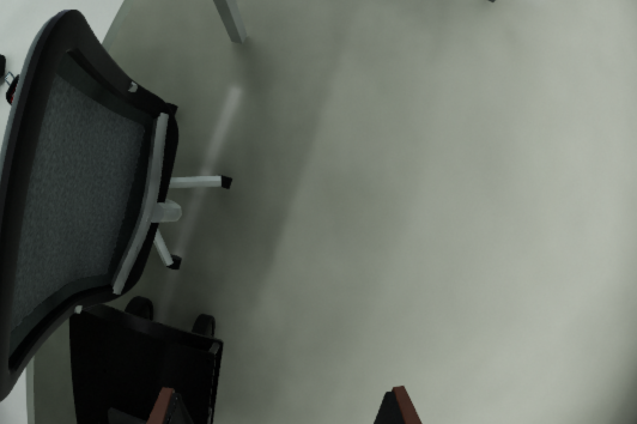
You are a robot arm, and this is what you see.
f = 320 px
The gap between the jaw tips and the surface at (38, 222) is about 38.5cm.
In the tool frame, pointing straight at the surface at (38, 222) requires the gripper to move down.
